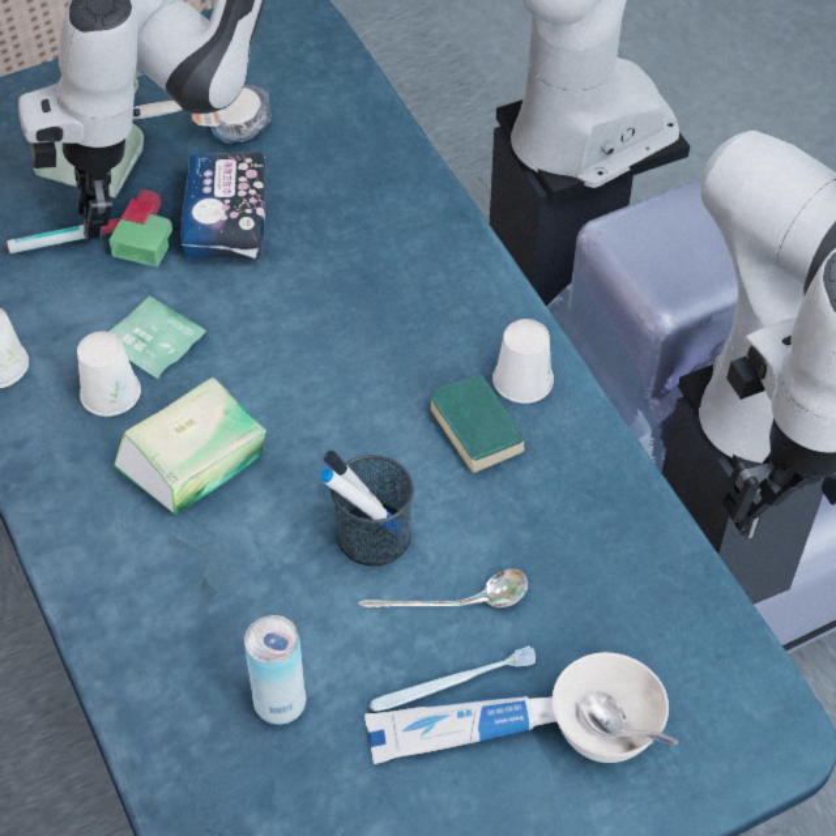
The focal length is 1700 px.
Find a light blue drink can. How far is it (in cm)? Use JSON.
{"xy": [281, 679], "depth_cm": 169.4}
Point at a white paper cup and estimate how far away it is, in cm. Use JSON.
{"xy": [524, 359], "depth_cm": 197.0}
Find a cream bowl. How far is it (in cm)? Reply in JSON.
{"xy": [626, 686], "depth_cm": 178.5}
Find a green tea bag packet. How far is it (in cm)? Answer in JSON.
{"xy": [163, 328], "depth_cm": 208.0}
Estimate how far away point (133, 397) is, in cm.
202.0
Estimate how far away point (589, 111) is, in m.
2.152
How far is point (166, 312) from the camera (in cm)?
209.7
